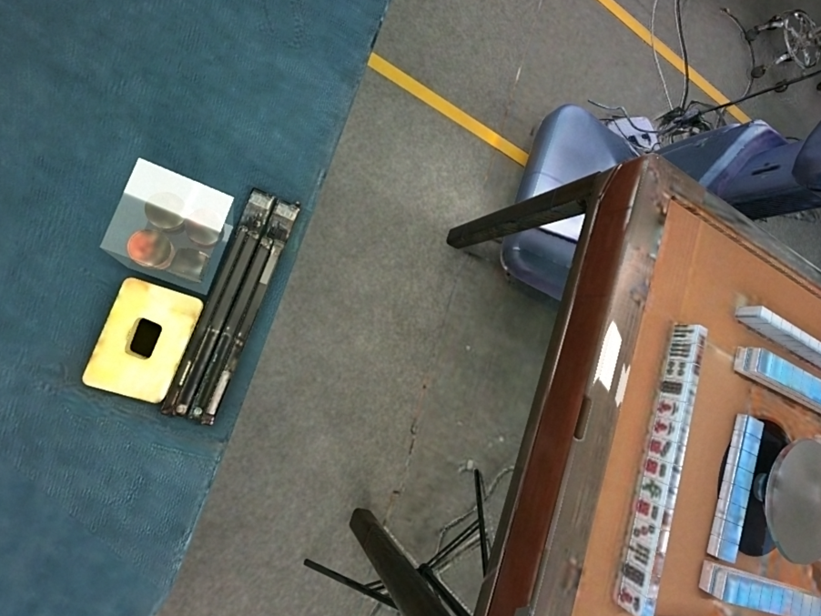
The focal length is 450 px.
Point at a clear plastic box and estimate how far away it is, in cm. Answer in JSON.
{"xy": [155, 207], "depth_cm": 38.4}
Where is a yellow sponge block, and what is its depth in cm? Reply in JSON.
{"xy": [146, 320], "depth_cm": 46.8}
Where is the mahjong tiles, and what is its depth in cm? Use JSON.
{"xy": [783, 374], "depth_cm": 83.8}
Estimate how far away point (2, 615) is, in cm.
41.6
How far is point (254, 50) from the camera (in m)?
0.53
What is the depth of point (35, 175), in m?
0.44
